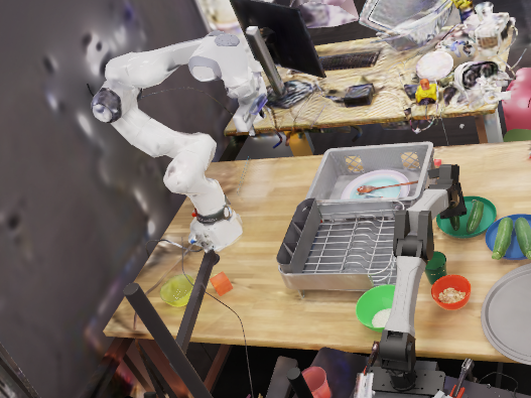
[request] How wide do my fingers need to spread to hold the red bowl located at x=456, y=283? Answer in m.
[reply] 0.11 metres
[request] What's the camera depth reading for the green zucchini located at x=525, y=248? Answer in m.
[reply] 2.01 metres
